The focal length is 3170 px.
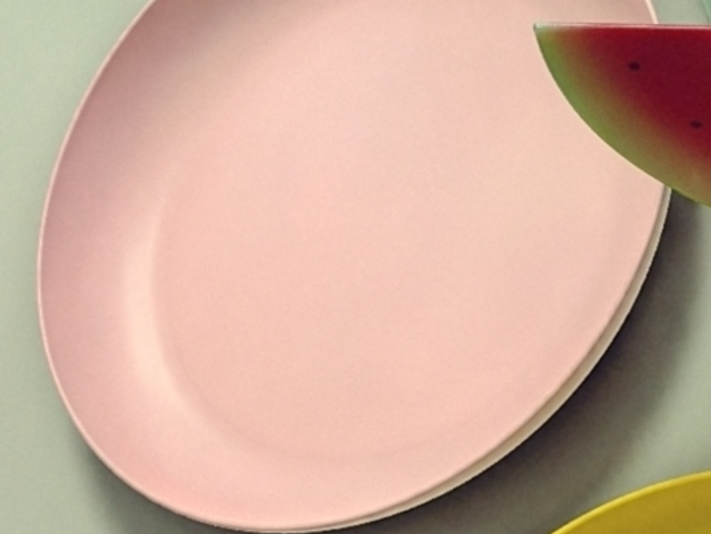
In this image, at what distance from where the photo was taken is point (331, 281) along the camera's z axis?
851 millimetres

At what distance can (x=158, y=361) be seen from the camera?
86.9 cm

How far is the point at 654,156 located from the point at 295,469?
16.2cm

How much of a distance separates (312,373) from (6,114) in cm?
15.5

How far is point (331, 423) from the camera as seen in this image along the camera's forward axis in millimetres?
833

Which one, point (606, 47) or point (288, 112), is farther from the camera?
point (288, 112)

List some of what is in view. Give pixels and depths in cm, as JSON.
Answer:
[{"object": "pink plate", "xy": [418, 195], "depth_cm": 84.8}]

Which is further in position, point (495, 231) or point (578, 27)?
point (495, 231)

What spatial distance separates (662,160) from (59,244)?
22.2cm

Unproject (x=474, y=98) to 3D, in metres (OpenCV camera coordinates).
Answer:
(0.032, -0.045, 0.851)

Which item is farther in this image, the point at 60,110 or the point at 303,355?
the point at 60,110

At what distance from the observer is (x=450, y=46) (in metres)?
0.86

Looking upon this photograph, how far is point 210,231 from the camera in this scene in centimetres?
88.0

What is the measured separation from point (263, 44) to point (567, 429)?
0.16 m

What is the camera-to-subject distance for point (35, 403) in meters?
0.89

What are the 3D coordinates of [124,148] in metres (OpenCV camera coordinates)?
(-0.065, -0.033, 0.895)

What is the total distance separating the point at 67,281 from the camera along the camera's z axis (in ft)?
2.88

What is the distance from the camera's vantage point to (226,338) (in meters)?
0.86
